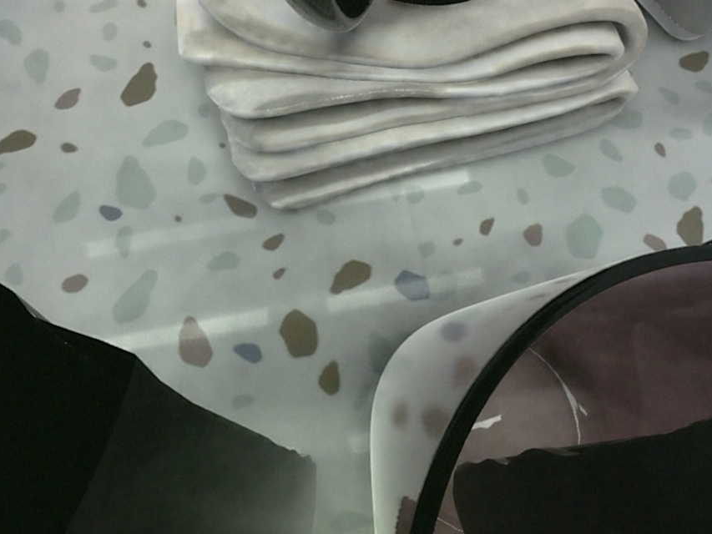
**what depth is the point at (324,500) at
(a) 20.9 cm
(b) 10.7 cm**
(b)

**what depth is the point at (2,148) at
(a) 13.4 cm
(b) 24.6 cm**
(a)

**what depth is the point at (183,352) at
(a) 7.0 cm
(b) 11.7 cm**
(b)

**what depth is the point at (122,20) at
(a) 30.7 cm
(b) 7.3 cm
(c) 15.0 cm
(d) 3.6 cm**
(c)

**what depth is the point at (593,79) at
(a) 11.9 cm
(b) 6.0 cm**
(a)

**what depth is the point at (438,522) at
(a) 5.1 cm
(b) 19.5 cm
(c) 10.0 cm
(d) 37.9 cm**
(c)

